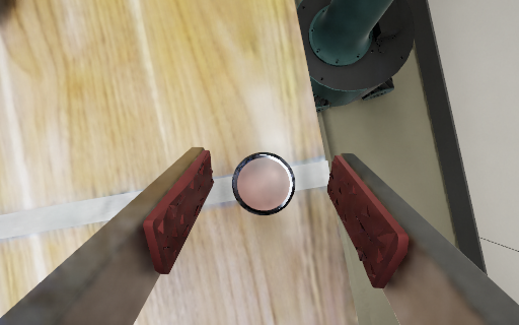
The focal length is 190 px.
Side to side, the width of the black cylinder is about 0.018m.
